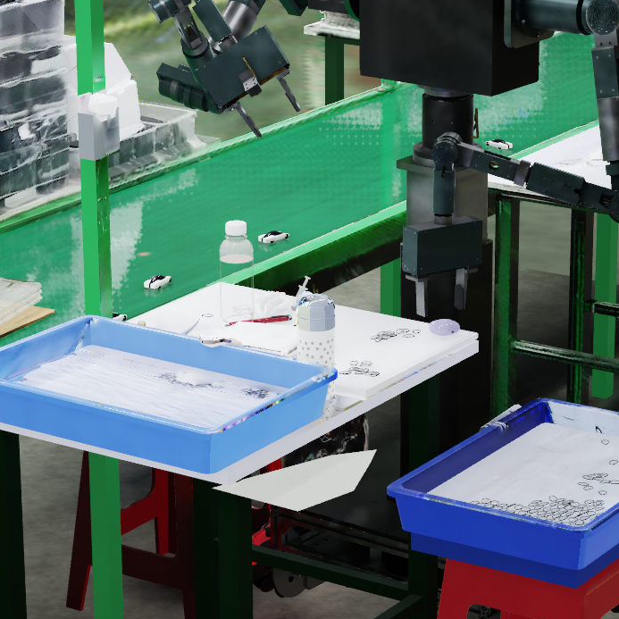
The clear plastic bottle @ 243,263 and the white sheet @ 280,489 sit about 0.71 meters from each other.
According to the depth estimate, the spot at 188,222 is 5.64 meters from the camera.
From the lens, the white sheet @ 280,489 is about 4.23 meters away.
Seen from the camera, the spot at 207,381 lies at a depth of 4.49 meters.
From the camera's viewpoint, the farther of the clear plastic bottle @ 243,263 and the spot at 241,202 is the spot at 241,202.
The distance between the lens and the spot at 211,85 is 4.80 meters.
